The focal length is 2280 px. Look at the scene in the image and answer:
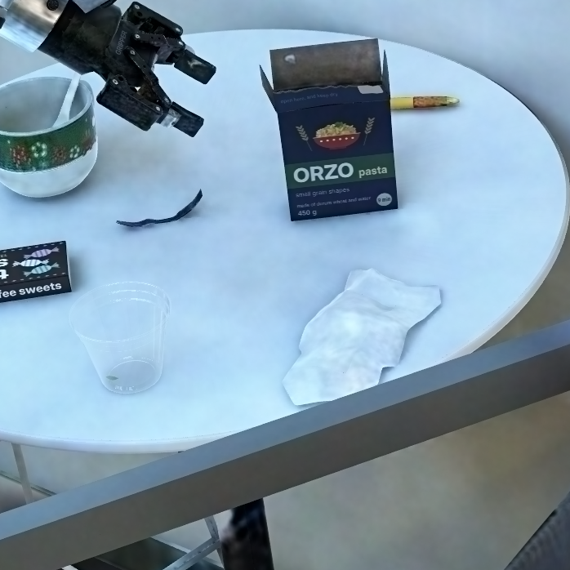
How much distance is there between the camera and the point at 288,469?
52.03 inches

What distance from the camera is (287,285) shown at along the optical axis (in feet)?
7.196

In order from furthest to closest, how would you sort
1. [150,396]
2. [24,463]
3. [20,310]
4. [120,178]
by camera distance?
[24,463] → [120,178] → [20,310] → [150,396]

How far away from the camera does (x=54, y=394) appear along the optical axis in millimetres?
2089

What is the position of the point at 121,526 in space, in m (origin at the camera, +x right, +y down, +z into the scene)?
(-0.093, 0.137, 1.296)

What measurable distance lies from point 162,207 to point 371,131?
244mm

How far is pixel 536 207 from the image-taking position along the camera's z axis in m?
2.259

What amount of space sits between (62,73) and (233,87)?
0.211m

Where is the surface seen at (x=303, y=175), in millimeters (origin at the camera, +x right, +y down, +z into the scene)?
(18, -108, 2255)

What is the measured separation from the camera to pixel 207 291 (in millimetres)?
2199

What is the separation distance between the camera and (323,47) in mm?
2234

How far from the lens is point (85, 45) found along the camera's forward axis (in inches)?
85.41

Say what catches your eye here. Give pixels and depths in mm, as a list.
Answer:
- white napkin (336, 347): 2072 mm
- small clear cup (140, 311): 2101 mm
- open dark blue box (349, 140): 2236 mm
- yellow pen (437, 102): 2432 mm
- candy package (11, 272): 2228 mm

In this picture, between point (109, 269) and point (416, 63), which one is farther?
point (416, 63)

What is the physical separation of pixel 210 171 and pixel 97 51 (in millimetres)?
255

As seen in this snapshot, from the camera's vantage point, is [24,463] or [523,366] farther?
[24,463]

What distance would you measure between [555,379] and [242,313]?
2.703ft

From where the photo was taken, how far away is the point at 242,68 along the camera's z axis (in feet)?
8.397
